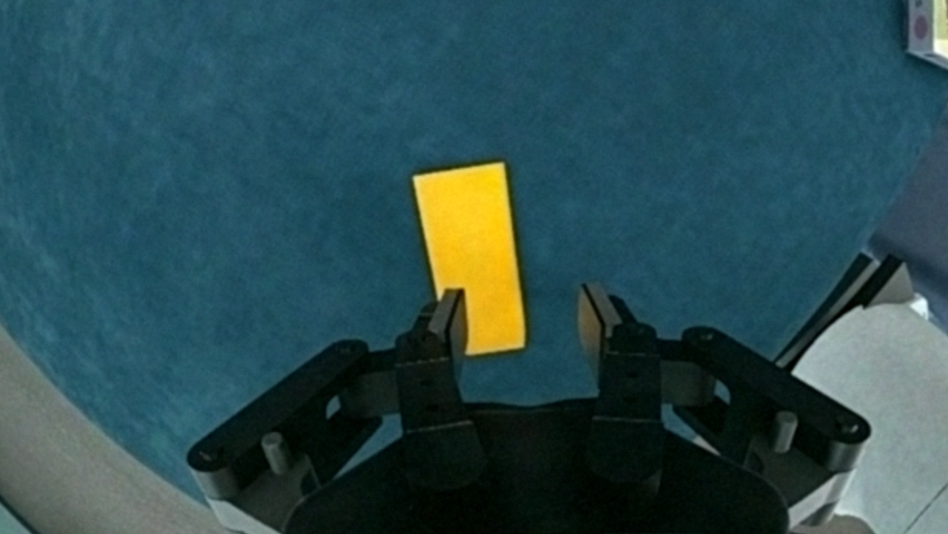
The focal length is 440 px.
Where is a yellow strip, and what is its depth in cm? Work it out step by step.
Pixel: (472, 212)
Edge pixels: (431, 267), (514, 254)
Apparent size = sqrt((514 - 431)^2 + (267 - 254)^2) = 84 px
Actual size ≈ 4.3 cm
Distance from the camera = focal length * actual size / apparent size = 440 * 4.3 / 84 = 22.5 cm
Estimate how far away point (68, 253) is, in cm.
20.2
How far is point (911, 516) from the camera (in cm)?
13.8
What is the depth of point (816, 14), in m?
0.20
